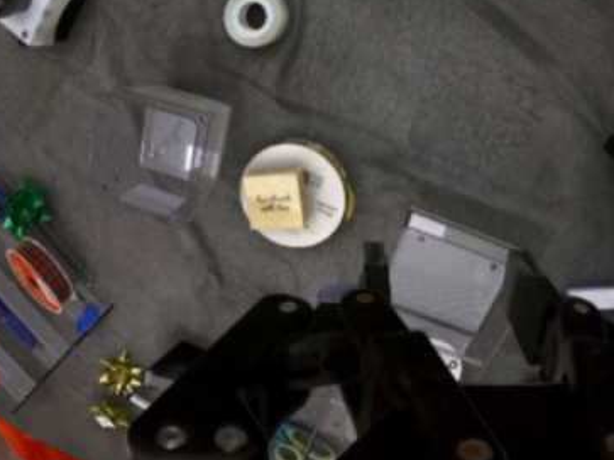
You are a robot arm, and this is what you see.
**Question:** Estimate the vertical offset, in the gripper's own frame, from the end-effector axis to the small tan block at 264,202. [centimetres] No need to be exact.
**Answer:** The gripper should go 6 centimetres down.

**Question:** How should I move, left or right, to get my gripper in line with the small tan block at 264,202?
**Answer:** Pretty sure it's left.

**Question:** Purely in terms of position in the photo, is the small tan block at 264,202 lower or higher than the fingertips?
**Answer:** The small tan block at 264,202 is higher in the photo.

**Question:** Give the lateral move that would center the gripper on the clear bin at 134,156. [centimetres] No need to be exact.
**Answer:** Maybe 24 centimetres left.

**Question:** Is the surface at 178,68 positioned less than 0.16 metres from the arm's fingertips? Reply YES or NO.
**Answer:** NO

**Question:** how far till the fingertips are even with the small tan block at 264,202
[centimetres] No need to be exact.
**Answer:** About 27 centimetres along the axis.

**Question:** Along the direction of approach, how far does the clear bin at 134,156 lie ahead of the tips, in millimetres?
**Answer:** The clear bin at 134,156: 296 millimetres.

